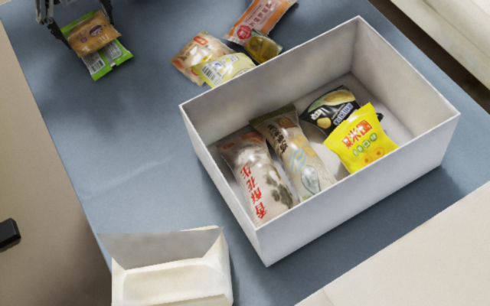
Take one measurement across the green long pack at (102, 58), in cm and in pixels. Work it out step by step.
Actual size ≈ 7.1 cm
Endpoints: (88, 68), (123, 46)
Size in pixels = sqrt((123 - 88)^2 + (68 - 46)^2) = 41 px
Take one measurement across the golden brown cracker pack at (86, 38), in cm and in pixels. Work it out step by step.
Actual size ≈ 7.9 cm
Endpoints: (73, 48), (109, 23)
Size in pixels = sqrt((109 - 73)^2 + (48 - 23)^2) = 44 px
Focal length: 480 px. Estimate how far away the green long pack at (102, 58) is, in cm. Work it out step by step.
Depth = focal length * actual size / size in pixels = 480 * 7.1 / 41 = 83.1 cm
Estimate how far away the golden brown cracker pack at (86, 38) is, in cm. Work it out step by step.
Depth = focal length * actual size / size in pixels = 480 * 7.9 / 44 = 86.2 cm
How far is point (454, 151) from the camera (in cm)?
70.2
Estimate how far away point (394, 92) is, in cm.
70.1
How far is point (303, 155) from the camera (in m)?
0.682
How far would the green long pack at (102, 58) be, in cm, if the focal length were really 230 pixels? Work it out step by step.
Depth = focal length * actual size / size in pixels = 230 * 7.1 / 41 = 39.8 cm
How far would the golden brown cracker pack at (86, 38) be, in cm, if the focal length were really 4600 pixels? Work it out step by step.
Depth = focal length * actual size / size in pixels = 4600 * 7.9 / 44 = 825.9 cm
